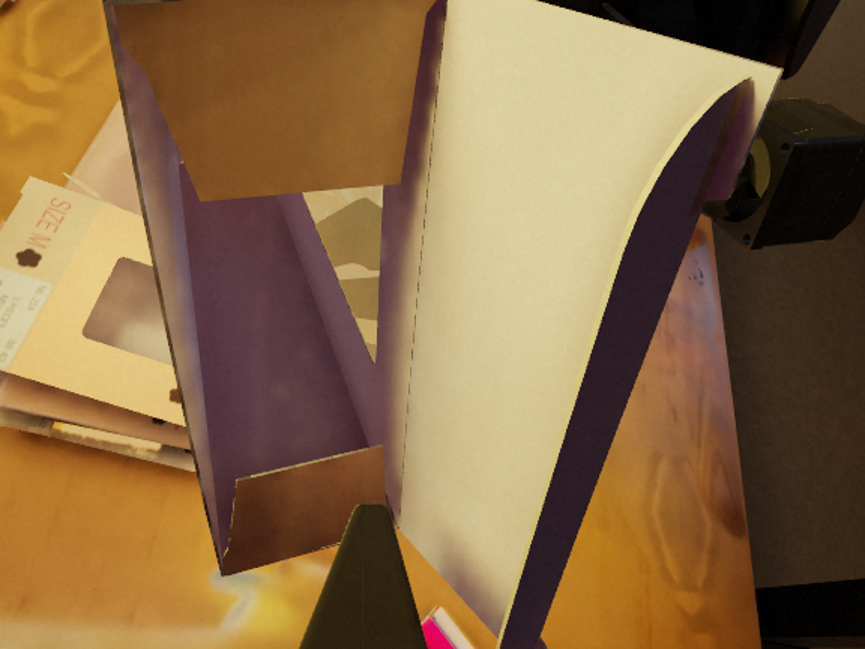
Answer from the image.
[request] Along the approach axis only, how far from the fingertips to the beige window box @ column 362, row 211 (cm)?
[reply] 4.2
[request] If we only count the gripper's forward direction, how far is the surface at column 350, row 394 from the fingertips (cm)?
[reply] 4.9
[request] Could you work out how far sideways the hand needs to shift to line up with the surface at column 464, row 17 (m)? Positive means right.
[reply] 0.011
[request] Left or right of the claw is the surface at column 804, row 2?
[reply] right
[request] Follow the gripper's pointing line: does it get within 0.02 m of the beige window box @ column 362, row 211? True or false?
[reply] false
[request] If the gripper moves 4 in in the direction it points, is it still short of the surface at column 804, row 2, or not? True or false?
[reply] true
